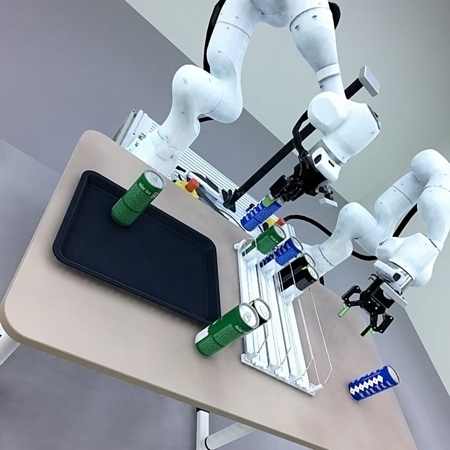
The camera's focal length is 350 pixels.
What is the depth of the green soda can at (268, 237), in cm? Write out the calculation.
Actual span ≈ 5.3 cm
Opposite edges: (264, 231), (275, 246)
Span in the image = sqrt((275 - 264)^2 + (246 - 231)^2) = 19 px
Distance from the camera = focal length * actual span / span in the image = 350 * 5.3 / 19 = 97.6 cm
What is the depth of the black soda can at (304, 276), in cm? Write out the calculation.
Actual span ≈ 5.2 cm
Opposite edges: (300, 269), (310, 285)
Span in the image = sqrt((310 - 300)^2 + (285 - 269)^2) = 19 px
Distance from the camera = focal length * actual span / span in the image = 350 * 5.2 / 19 = 95.8 cm
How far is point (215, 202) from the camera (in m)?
1.523
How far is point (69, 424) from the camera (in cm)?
129.7
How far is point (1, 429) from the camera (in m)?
1.153
